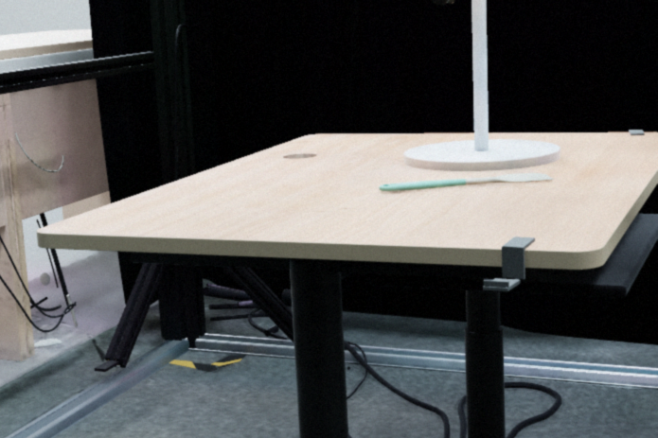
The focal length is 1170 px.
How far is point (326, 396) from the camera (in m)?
1.197
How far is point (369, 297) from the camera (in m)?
2.861
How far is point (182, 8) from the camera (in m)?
2.682
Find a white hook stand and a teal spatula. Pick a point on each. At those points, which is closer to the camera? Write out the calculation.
White hook stand: at (469, 153), depth: about 155.2 cm
Teal spatula: at (437, 183), depth: about 136.7 cm
Comparison: 136.7 < 155.2
Closer to the camera: teal spatula
